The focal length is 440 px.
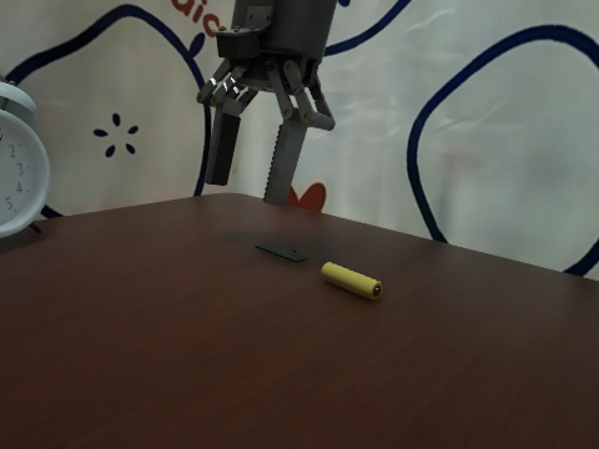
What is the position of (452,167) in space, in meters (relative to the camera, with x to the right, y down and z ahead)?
(0.155, -0.058, 0.443)

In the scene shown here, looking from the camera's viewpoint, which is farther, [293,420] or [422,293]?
[422,293]

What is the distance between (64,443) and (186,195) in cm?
45.0

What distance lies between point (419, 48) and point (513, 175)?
156 mm

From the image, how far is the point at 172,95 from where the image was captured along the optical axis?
1.781ft

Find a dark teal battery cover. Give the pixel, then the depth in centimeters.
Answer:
(270,247), 40.6 centimeters

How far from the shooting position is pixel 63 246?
38.6cm

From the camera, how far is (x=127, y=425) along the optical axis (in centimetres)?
18.3

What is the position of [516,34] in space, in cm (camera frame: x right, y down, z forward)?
(19.1, -16.8, 38.4)

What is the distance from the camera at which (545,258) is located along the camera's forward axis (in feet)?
1.35

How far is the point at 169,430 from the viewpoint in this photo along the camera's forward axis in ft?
0.59

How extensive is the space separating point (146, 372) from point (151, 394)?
0.02 meters

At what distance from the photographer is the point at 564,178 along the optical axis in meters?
0.38

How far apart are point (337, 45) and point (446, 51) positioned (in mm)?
142

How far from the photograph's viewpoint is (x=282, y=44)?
33.2 cm

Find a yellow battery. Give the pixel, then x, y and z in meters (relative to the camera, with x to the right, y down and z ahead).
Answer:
(360, 287), at (0.043, 0.045, 0.312)

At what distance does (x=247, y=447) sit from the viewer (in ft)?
0.57

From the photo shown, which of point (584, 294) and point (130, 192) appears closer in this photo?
point (584, 294)

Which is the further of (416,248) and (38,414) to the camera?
(416,248)
